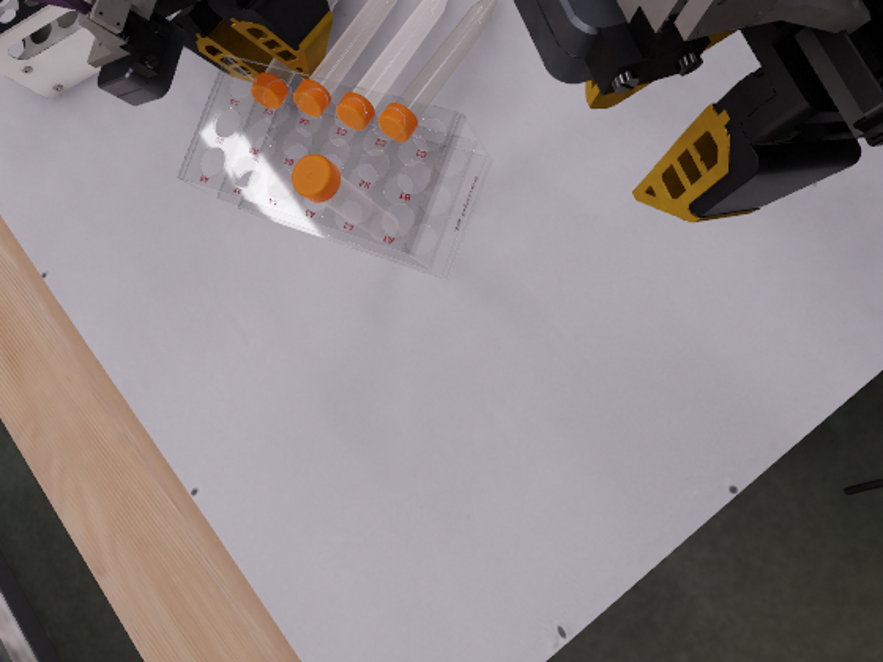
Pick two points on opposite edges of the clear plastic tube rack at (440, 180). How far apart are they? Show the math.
Real span ≈ 16.6 cm
Opposite edges: (203, 111), (475, 204)
Span in the image = sqrt((475 - 203)^2 + (204 - 111)^2) = 287 px
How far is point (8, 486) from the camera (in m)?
1.372
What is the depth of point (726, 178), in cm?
23.5
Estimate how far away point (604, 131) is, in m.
0.431
